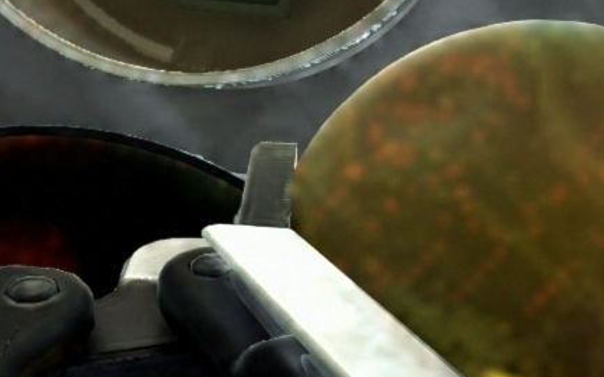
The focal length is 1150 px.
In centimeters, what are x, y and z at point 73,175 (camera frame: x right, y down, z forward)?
(-5.3, -0.3, 26.9)

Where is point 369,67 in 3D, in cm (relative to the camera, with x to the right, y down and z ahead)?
(1.9, -3.3, 31.8)

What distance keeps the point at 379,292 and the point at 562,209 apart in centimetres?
2.2

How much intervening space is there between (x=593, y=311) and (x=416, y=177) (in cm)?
2.4

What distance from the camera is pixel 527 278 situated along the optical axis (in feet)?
0.388

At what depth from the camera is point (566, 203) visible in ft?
0.392

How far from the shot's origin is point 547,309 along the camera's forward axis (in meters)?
0.118

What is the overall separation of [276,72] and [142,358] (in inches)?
4.87

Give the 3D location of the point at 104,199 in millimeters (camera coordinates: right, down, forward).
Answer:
(-48, 3, 279)

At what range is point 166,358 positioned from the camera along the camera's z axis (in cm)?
11.7

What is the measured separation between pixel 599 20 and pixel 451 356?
0.212 m

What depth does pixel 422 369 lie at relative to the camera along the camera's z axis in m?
0.088

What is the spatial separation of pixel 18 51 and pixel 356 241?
221 mm

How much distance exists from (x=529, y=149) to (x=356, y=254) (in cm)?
2.2

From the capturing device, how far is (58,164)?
0.862 ft

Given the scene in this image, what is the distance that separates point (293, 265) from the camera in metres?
0.112

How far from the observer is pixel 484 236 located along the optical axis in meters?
0.121

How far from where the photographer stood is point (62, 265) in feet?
0.894
